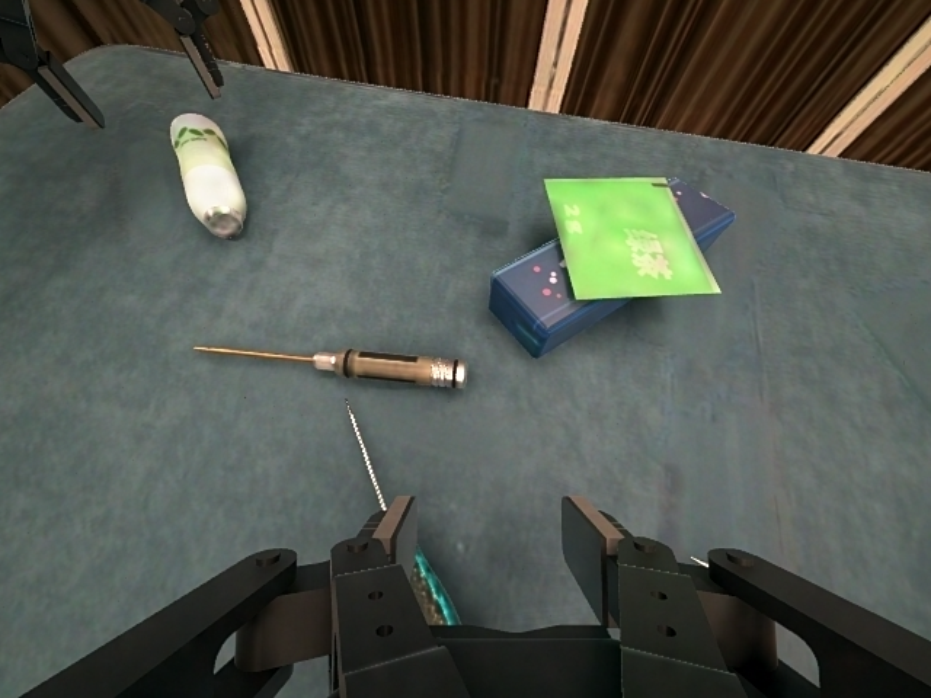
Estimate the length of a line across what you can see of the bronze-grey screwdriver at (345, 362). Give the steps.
Actual span ≈ 17.2 cm
Opposite edges: (193, 348), (466, 374)
Span in pixels = √((466 - 193)² + (374 - 348)²) = 274 px
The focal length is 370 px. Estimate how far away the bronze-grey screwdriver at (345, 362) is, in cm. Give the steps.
Distance = focal length × actual span / span in pixels = 370 × 17.2 / 274 = 23.2 cm
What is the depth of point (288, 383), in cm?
23.2
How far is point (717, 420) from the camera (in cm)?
22.2
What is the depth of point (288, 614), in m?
0.077
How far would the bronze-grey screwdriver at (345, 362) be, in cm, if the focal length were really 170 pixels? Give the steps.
Distance = focal length × actual span / span in pixels = 170 × 17.2 / 274 = 10.7 cm
